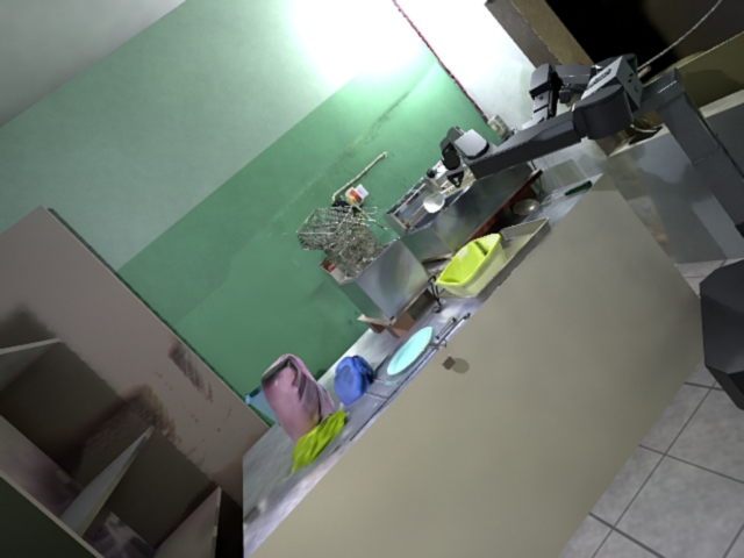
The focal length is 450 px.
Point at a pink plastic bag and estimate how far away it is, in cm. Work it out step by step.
Location: (290, 376)
Endpoints: (269, 367), (317, 425)
Apparent size = sqrt((317 - 269)**2 + (425 - 367)**2) = 75 px
Real size ~ 29.7 cm
Distance = focal length * real size / apparent size = 450 * 29.7 / 75 = 178.2 cm
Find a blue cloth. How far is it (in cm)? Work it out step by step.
Location: (355, 370)
Endpoints: (336, 394), (367, 362)
Apparent size = sqrt((367 - 336)**2 + (394 - 362)**2) = 45 px
Real size ~ 17.4 cm
Distance = focal length * real size / apparent size = 450 * 17.4 / 45 = 174.0 cm
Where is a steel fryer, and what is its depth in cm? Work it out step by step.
Location: (372, 298)
Endpoints: (371, 264), (404, 303)
Apparent size = sqrt((404 - 371)**2 + (303 - 264)**2) = 51 px
Real size ~ 21.5 cm
Distance = focal length * real size / apparent size = 450 * 21.5 / 51 = 189.7 cm
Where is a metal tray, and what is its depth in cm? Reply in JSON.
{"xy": [516, 235], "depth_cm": 189.6}
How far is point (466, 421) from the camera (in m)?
1.551
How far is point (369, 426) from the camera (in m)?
1.461
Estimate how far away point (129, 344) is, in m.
2.127
